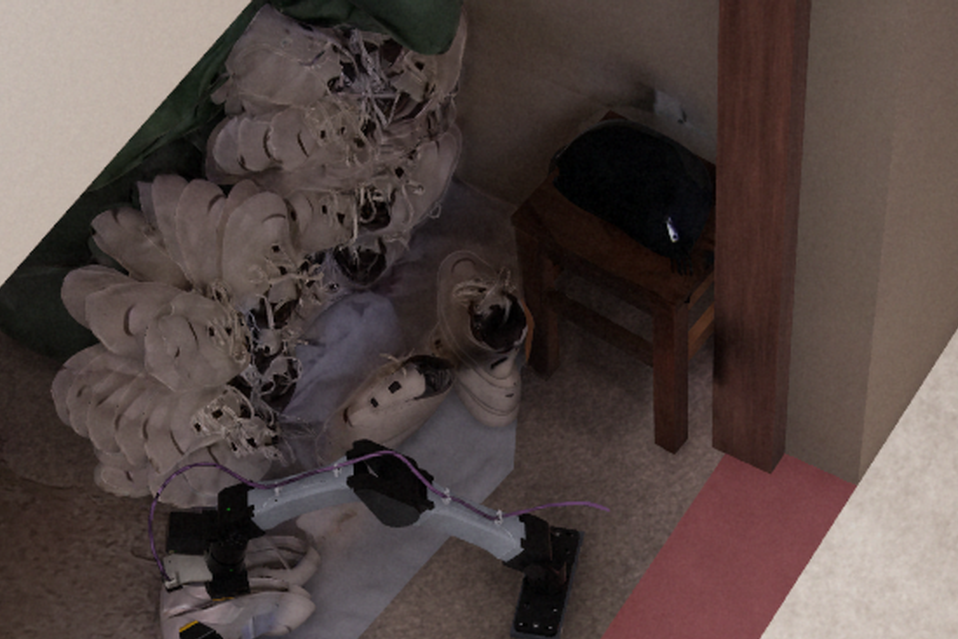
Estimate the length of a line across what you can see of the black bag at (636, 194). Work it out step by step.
True size ≈ 17.1 cm
Opposite edges: (615, 226), (673, 141)
Size in pixels = sqrt((673 - 615)^2 + (226 - 141)^2) = 103 px
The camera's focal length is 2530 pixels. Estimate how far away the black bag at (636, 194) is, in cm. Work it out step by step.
Distance from the camera = focal length * true size / size in pixels = 2530 * 17.1 / 103 = 420.0 cm
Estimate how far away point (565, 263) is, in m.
4.099
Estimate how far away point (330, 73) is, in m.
4.062
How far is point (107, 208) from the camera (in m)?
4.182
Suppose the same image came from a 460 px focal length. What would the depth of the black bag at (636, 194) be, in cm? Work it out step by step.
Distance from the camera = focal length * true size / size in pixels = 460 * 17.1 / 103 = 76.4 cm
